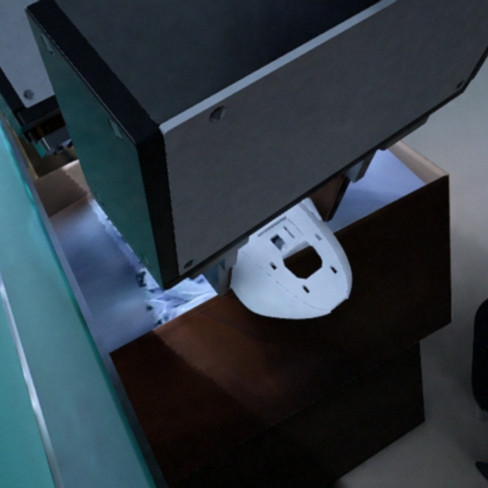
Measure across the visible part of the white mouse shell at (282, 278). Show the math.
True size ~ 5.5 cm
Endpoints: (244, 304), (338, 241)
Size in the image = sqrt((338 - 244)**2 + (304 - 241)**2) = 113 px
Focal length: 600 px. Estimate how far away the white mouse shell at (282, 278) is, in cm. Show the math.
Depth = focal length * true size / size in the image = 600 * 5.5 / 113 = 29.2 cm
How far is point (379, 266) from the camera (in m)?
0.756
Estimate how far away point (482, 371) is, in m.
0.849
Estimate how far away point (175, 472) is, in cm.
79.8
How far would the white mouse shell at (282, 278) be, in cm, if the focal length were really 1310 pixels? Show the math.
Depth = focal length * true size / size in the image = 1310 * 5.5 / 113 = 63.8 cm
